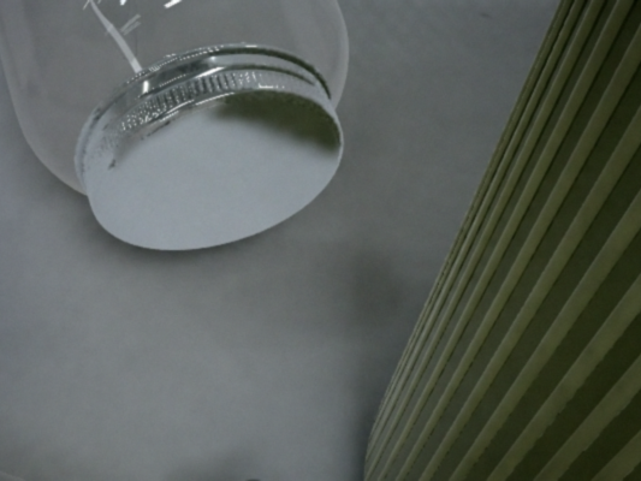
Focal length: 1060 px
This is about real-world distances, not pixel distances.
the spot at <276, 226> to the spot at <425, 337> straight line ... 87 mm.
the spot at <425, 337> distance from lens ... 179 mm.
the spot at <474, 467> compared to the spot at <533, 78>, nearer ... The spot at <533, 78>.
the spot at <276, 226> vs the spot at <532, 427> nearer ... The spot at <532, 427>.
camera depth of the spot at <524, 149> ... 130 mm.
